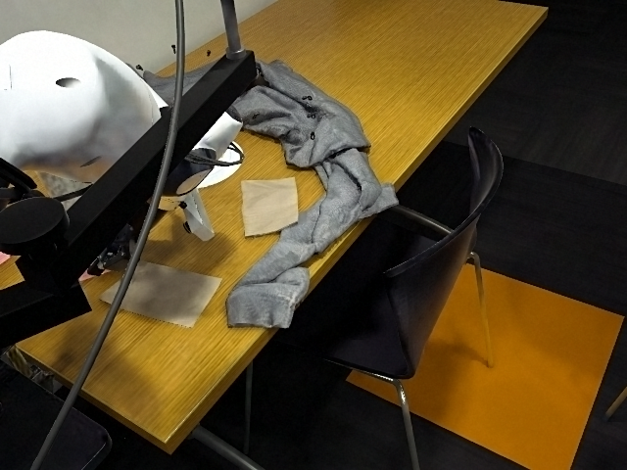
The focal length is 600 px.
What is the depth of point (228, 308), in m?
0.884
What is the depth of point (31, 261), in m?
0.316
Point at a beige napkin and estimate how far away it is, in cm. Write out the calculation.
Position in the image: (265, 201)
Edges: (242, 209), (297, 206)
Size in pixels = √((297 - 242)² + (209 - 206)²) = 55 px
Real size ≈ 10.0 cm
Distance = focal length · real size / size in pixels = 600 · 10.0 / 55 = 109.1 cm
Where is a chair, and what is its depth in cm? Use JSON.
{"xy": [362, 299], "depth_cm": 138.4}
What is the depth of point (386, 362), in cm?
120.6
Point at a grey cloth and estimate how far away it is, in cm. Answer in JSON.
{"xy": [345, 155], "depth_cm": 109.6}
